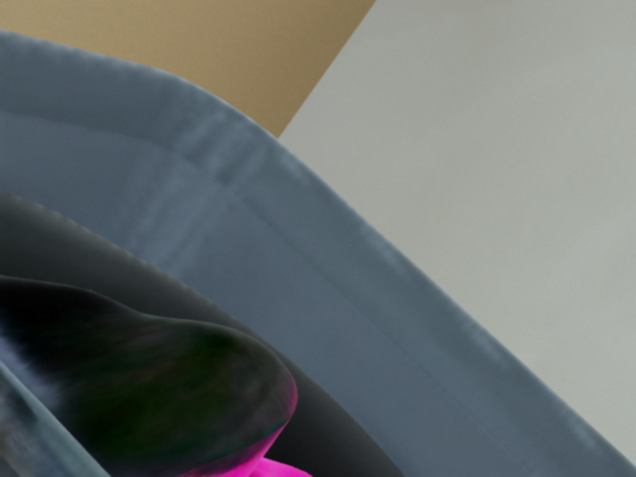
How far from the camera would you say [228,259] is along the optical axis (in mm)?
1201

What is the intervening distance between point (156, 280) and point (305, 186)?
167 mm

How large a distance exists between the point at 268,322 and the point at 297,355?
2.2cm

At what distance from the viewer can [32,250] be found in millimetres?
1004

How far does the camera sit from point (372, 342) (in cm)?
116.5

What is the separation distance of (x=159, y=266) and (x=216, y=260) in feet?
0.092

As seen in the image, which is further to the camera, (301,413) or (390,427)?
(390,427)

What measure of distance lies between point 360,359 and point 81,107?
169 mm

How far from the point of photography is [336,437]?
1.023 meters

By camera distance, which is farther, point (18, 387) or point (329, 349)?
point (329, 349)

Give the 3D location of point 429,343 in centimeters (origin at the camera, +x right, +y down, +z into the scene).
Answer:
(5.0, 4.7, 115.2)

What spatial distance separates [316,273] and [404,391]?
72mm

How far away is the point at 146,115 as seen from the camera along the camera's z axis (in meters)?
1.183

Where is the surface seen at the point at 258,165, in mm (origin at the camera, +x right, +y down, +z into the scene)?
(-28, -34, 1204)

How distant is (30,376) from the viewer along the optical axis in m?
0.796

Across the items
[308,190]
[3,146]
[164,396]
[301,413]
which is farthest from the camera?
[308,190]

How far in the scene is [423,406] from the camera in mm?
1148

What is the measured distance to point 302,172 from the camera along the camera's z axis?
1.196 m

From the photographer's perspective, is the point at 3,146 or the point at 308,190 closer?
the point at 3,146

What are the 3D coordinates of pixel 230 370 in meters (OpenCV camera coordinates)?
(-0.026, 0.039, 0.755)

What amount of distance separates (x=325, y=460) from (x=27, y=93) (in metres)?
0.225

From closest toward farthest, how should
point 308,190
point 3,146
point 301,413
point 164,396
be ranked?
point 164,396
point 301,413
point 3,146
point 308,190

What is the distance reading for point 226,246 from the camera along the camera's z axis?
1203 millimetres
